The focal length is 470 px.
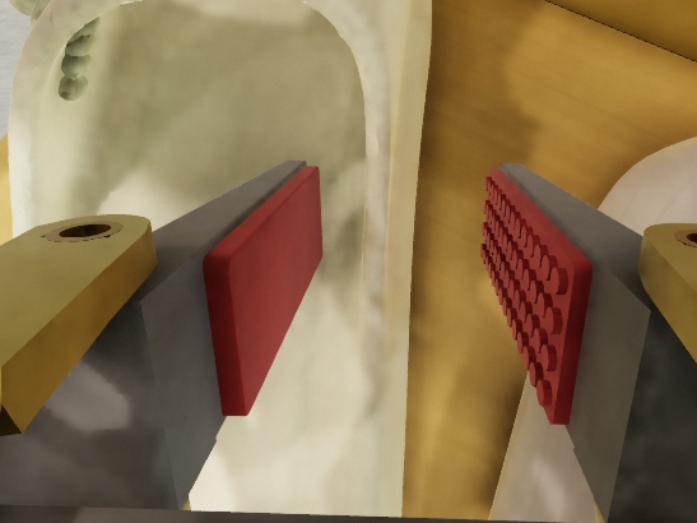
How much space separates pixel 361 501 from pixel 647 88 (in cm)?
15.8

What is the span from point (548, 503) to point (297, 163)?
8.6 centimetres

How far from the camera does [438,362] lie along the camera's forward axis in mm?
132

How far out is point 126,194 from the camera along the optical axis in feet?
0.430

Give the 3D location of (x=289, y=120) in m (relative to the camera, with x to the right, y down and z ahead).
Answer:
(-0.016, -0.040, 0.135)

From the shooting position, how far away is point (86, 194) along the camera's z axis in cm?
12.9

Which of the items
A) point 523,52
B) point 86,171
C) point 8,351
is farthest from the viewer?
point 523,52

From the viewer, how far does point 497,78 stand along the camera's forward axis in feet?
0.525

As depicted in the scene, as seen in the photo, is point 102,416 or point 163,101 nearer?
point 102,416

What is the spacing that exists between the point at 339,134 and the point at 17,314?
0.362 feet

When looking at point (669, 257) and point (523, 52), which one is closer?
point (669, 257)

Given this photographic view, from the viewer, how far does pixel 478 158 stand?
0.151m

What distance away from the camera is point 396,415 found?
0.115 m

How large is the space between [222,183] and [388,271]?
5.2 centimetres

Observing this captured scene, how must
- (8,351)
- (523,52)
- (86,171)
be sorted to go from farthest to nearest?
(523,52), (86,171), (8,351)

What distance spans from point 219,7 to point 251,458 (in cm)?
13.2

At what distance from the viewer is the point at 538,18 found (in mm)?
167

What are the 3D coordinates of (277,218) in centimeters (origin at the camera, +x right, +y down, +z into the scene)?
(-1.0, -0.6, 7.2)

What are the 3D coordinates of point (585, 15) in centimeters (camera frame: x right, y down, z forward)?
(8.9, -9.2, 16.5)

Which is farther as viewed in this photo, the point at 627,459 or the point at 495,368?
the point at 495,368

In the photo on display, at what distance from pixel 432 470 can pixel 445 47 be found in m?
0.139

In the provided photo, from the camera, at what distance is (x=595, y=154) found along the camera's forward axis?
0.483 ft

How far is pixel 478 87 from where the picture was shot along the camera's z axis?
160 mm
